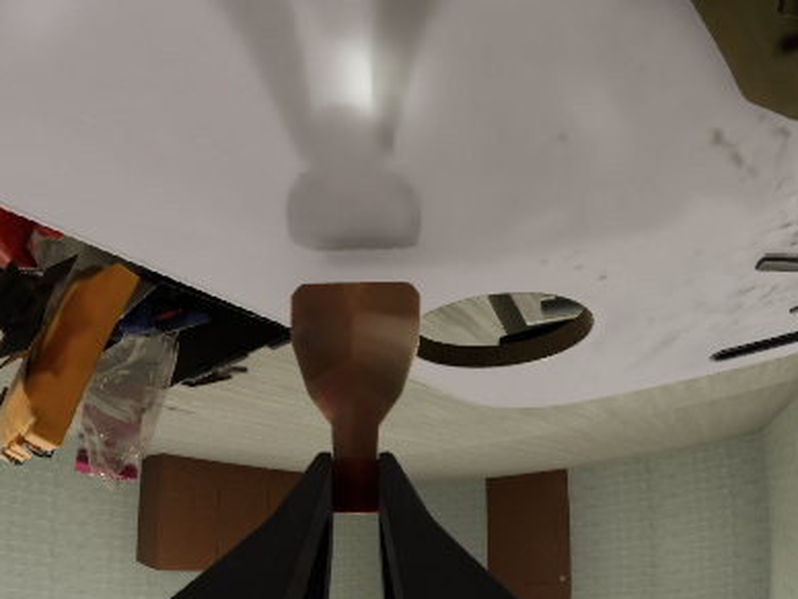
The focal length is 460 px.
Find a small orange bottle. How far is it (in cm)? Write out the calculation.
Location: (356, 328)
Endpoints: (355, 282), (355, 456)
Size in the image = 456 - 282 = 174 px
Actual size ≈ 4.4 cm
Depth = focal length × actual size / size in the image = 460 × 4.4 / 174 = 11.6 cm
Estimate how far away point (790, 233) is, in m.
0.099
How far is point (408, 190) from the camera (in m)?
0.103
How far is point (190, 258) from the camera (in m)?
0.130
